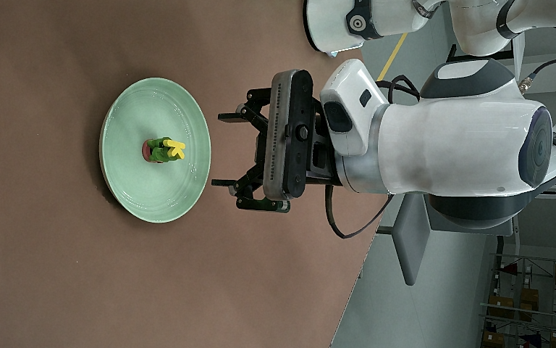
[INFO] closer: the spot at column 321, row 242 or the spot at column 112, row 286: spot at column 112, row 286
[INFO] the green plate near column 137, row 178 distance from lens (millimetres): 655
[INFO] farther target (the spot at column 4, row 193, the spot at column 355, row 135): spot at column 4, row 193
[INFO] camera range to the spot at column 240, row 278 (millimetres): 868
